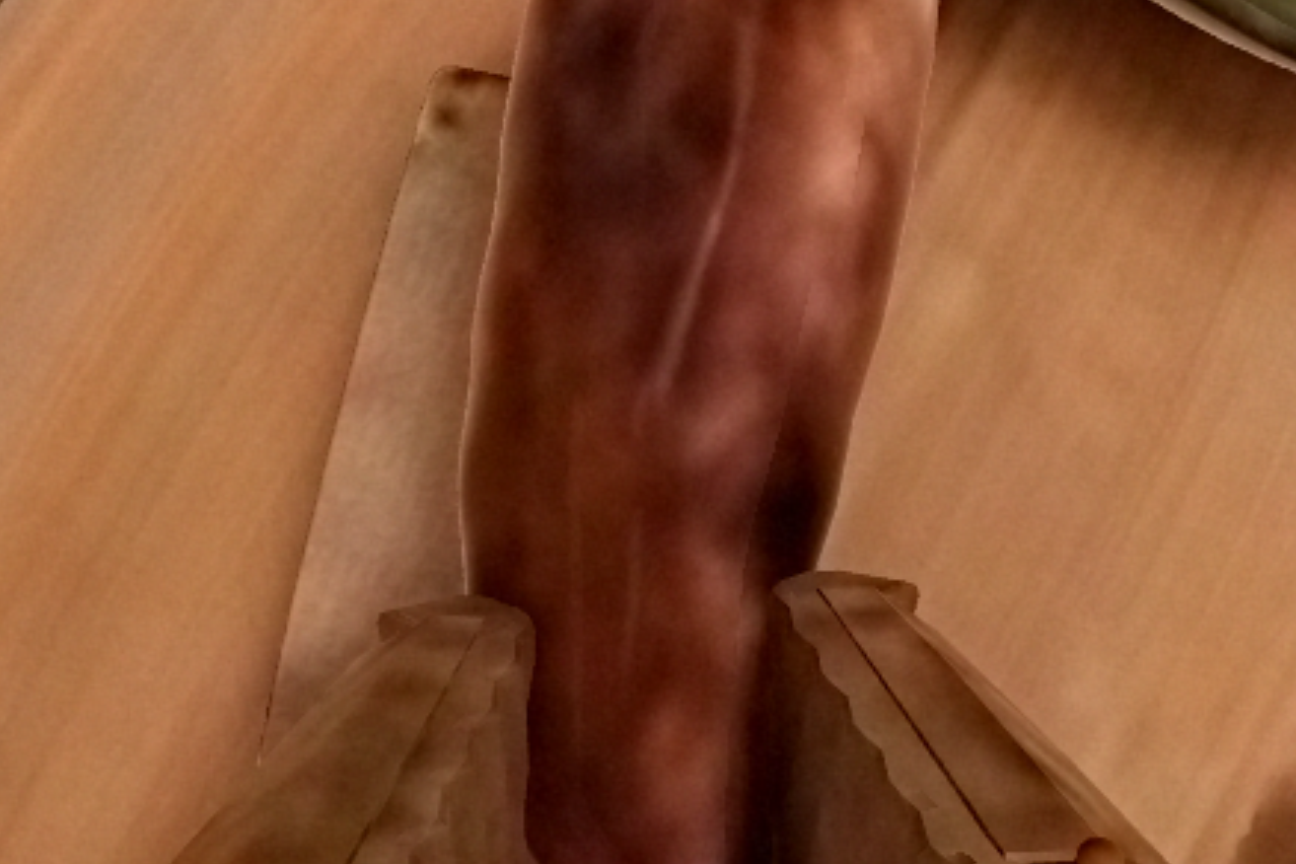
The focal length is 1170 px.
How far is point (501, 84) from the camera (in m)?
0.161
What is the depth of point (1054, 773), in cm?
7.7
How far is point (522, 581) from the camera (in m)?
0.099
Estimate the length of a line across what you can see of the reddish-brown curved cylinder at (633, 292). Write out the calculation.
Actual size ≈ 3.6 cm
Edge pixels: (482, 265), (881, 337)
Apparent size = sqrt((881 - 482)^2 + (337 - 265)^2) = 405 px
